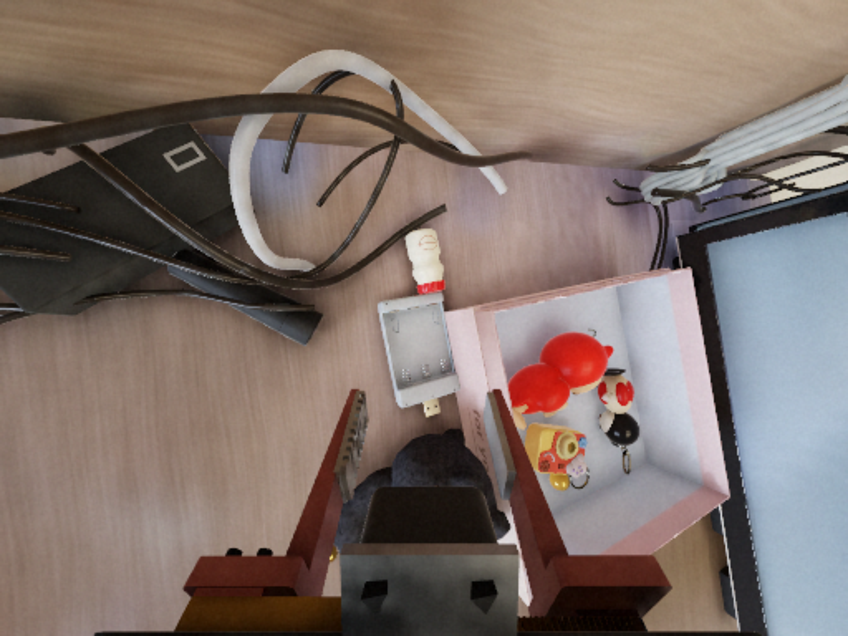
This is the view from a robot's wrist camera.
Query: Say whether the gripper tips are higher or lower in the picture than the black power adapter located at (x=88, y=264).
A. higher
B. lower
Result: B. lower
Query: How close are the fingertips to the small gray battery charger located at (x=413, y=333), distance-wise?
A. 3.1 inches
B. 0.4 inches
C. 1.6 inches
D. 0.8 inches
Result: A. 3.1 inches
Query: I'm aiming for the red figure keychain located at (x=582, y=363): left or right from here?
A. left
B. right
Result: B. right
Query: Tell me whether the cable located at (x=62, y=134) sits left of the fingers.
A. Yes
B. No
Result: A. Yes
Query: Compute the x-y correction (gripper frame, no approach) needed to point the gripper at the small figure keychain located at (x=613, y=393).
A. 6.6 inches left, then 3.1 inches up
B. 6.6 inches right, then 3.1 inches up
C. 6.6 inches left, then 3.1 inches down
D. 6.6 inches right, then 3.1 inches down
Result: D. 6.6 inches right, then 3.1 inches down
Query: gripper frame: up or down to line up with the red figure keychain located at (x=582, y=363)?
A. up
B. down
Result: B. down
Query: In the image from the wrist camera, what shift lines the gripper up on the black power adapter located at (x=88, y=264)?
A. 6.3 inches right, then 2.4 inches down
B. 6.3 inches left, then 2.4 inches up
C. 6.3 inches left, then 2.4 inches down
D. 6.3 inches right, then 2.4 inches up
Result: B. 6.3 inches left, then 2.4 inches up
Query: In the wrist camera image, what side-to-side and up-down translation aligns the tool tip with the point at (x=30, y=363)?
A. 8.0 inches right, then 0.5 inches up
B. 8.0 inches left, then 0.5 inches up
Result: B. 8.0 inches left, then 0.5 inches up
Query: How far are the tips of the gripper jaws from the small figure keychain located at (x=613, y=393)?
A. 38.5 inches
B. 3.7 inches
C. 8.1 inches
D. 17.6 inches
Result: C. 8.1 inches
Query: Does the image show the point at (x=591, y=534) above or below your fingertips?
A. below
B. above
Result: A. below
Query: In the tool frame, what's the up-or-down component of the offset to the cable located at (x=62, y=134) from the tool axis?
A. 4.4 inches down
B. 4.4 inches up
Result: B. 4.4 inches up
